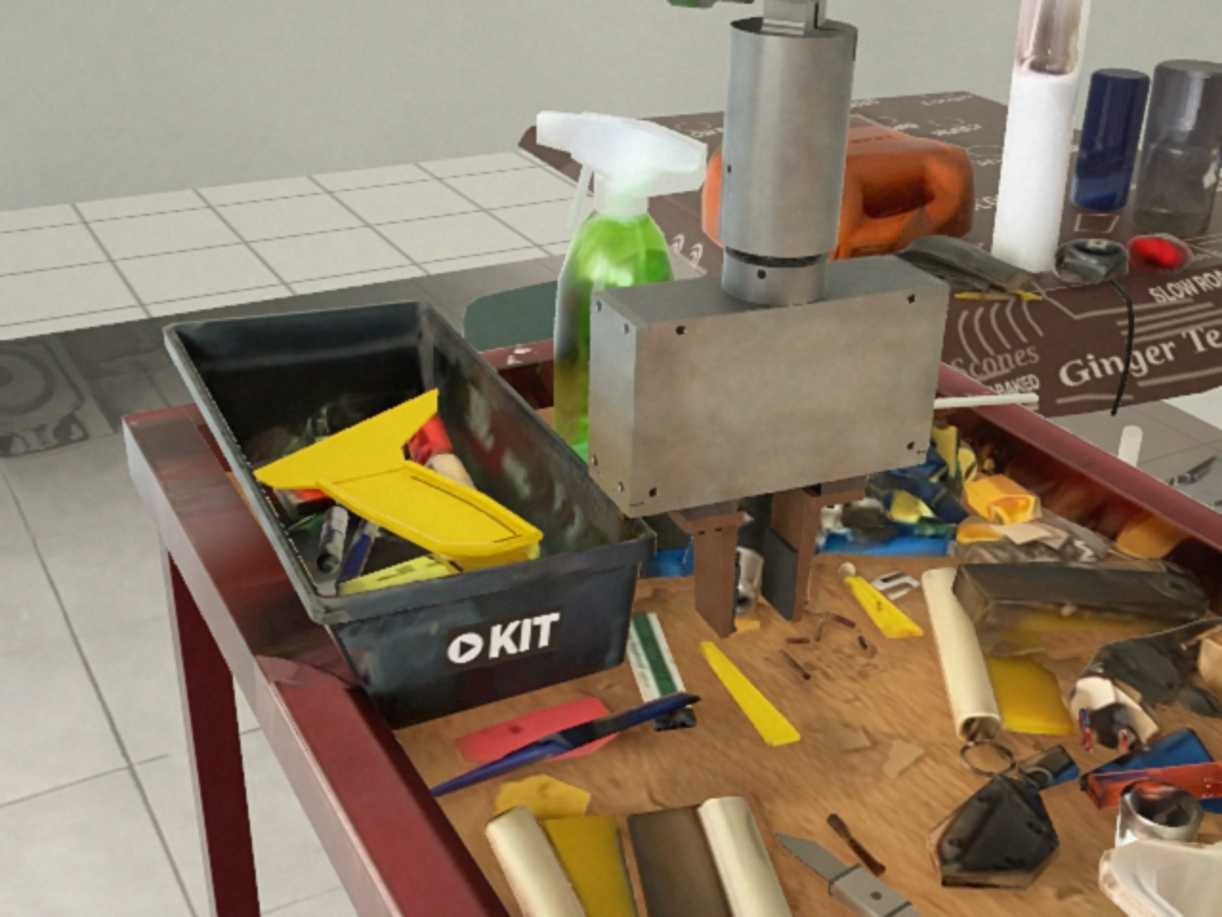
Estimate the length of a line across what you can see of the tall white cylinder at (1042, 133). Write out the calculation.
Actual size ≈ 6.6 cm
Edges: (1006, 128), (1072, 137)
Size in the image = √((1072 − 1006)² + (137 − 128)²) = 67 px
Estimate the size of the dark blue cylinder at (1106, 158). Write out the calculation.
Actual size ≈ 16.0 cm
Edges: (1097, 210), (1122, 69)
Size in the image = √((1122 − 1097)² + (210 − 69)²) = 143 px
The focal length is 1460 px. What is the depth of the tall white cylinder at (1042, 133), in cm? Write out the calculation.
Depth = focal length × actual size ÷ size in the image = 1460 × 6.6 ÷ 67 = 143.8 cm
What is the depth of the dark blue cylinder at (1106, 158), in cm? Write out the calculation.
Depth = focal length × actual size ÷ size in the image = 1460 × 16.0 ÷ 143 = 163.4 cm
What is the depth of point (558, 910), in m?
0.539
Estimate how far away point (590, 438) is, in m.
0.613
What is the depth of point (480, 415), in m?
0.831
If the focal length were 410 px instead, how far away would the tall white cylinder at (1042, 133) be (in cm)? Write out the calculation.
Depth = focal length × actual size ÷ size in the image = 410 × 6.6 ÷ 67 = 40.4 cm
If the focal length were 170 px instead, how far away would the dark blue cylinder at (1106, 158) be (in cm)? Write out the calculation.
Depth = focal length × actual size ÷ size in the image = 170 × 16.0 ÷ 143 = 19.0 cm
